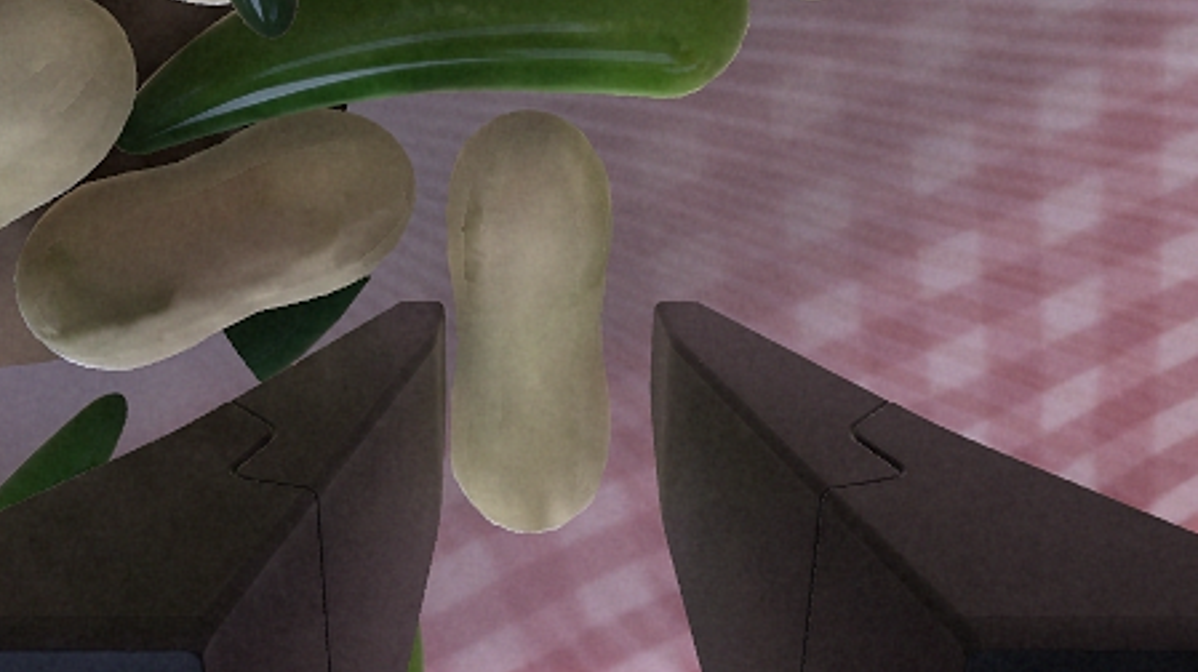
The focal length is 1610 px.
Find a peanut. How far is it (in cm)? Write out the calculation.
Position in the image: (113, 262)
Endpoints: (18, 309), (413, 169)
Apparent size = √((413 − 18)² + (309 − 169)²) = 419 px
Actual size ≈ 3.4 cm
Distance from the camera = focal length × actual size / apparent size = 1610 × 3.4 / 419 = 13.1 cm
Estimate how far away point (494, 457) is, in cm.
14.5
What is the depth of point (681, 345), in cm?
12.5
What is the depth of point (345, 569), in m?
0.099
